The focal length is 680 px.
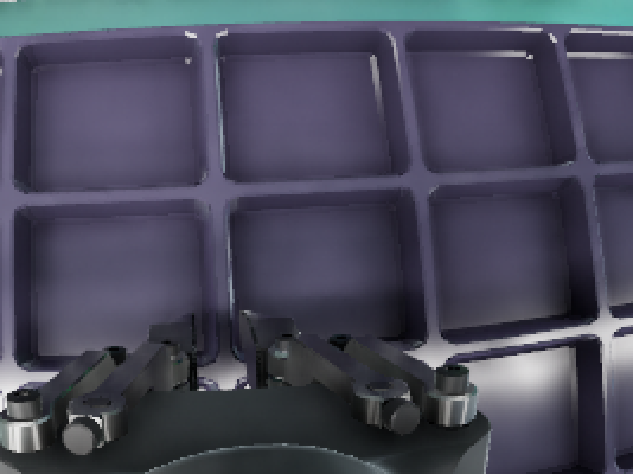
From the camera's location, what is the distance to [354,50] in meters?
0.259

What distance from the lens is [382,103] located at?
259mm

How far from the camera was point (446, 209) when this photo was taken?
25.9 cm

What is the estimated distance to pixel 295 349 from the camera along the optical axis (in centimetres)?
15.4

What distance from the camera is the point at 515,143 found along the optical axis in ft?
0.884

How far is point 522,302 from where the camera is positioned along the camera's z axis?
260 millimetres

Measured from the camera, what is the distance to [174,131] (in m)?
0.243

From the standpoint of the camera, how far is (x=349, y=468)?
3.54 inches

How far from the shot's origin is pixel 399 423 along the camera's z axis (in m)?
0.117
